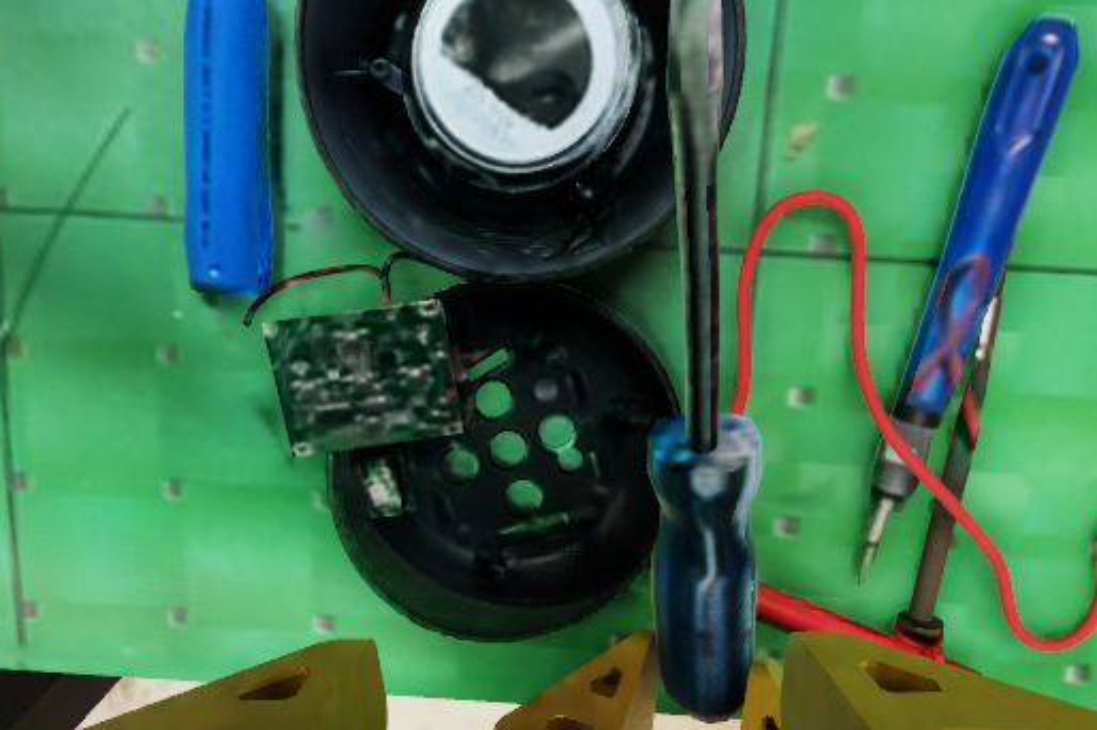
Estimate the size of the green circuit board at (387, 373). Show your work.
Real span ≈ 4.7 cm
Endpoints: (277, 390), (452, 364)
Apparent span = √((452 − 277)² + (390 − 364)²) = 177 px
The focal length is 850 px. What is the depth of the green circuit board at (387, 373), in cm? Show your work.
Distance = focal length × real span / apparent span = 850 × 4.7 / 177 = 22.6 cm
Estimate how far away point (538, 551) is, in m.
0.252
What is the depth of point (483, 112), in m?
0.193
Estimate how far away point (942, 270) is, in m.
0.224
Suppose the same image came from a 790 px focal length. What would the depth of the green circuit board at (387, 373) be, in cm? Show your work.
Distance = focal length × real span / apparent span = 790 × 4.7 / 177 = 21.0 cm
